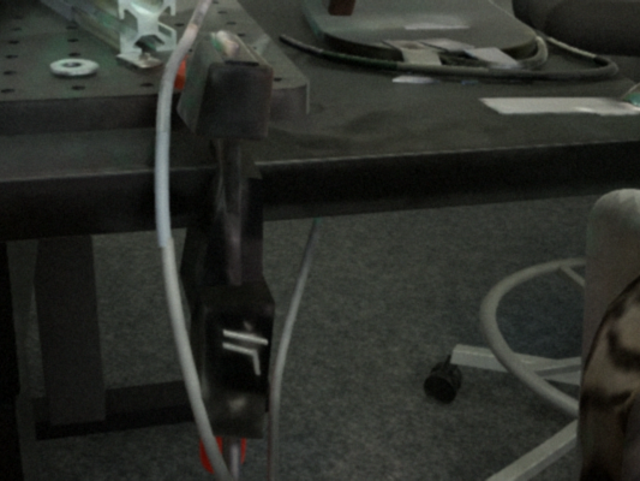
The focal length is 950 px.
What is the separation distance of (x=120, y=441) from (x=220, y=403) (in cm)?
119.1

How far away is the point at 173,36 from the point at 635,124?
0.195m

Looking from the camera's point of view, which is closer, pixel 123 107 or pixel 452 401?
pixel 123 107

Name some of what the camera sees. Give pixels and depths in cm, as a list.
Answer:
- light grey washer (85, 64): 37.2 cm
- clamp (219, 279): 31.7 cm

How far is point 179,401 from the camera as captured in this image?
1397mm

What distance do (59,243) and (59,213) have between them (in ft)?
3.137

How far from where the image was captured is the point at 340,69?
43.7 centimetres

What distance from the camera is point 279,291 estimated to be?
1922 millimetres

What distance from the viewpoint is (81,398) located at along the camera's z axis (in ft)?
4.404

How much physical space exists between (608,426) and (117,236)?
202.5cm

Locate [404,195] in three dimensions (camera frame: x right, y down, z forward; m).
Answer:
(0.031, -0.016, 0.347)

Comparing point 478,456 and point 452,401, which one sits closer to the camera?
point 478,456

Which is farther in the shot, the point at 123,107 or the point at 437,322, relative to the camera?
the point at 437,322

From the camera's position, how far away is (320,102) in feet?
1.273

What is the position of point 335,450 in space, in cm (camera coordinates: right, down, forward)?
(2.4, 32.2, 145.8)

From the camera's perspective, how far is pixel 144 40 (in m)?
0.416

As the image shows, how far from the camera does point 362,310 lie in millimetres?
1866

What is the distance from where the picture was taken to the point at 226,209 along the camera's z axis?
0.308 metres
